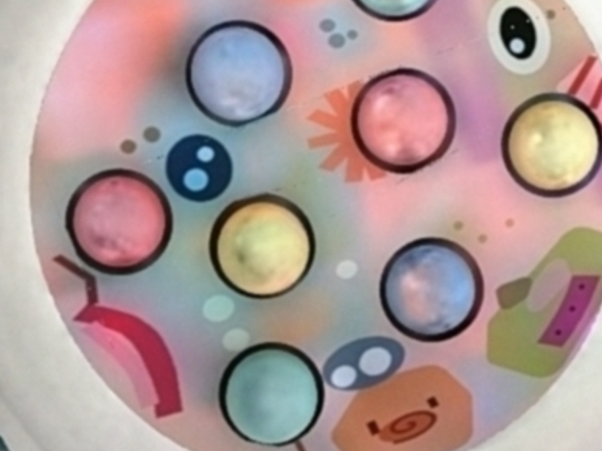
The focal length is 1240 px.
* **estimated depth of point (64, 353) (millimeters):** 301
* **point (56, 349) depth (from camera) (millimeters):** 301
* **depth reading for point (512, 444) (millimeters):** 304
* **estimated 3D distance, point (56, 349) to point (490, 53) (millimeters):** 127
